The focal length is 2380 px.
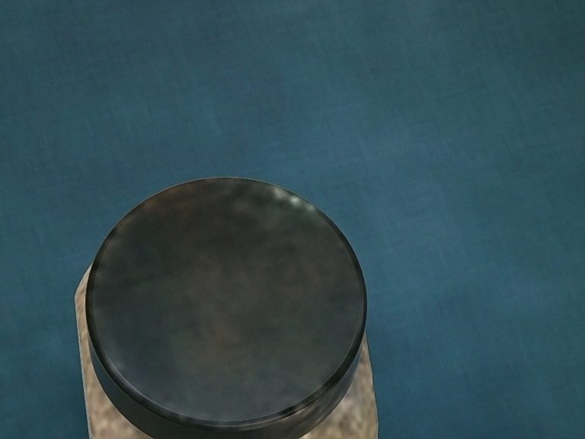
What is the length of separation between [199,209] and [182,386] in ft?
0.15

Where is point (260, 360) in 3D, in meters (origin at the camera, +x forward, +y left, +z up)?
(0.540, 0.007, -0.032)

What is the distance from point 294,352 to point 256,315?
0.041 feet

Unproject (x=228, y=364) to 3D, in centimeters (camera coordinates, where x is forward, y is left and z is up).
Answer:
(53.9, 1.4, -3.3)

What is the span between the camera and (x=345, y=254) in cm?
55.3

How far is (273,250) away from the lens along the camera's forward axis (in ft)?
1.81

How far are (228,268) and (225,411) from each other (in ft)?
0.12

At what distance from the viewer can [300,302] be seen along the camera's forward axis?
0.55m

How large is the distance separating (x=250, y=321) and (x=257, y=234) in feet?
0.07

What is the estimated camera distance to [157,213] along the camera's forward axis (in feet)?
1.82

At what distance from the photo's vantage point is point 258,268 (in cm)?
55.1

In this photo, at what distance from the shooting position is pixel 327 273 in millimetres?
551

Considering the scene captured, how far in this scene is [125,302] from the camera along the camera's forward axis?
545 mm

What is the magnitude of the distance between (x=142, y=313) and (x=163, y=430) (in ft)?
0.09

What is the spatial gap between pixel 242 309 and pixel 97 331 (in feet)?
0.11

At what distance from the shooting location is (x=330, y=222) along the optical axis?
557mm

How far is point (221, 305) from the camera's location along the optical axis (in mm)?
546

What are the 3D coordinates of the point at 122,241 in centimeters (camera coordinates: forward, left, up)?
(55.3, 4.0, -0.5)
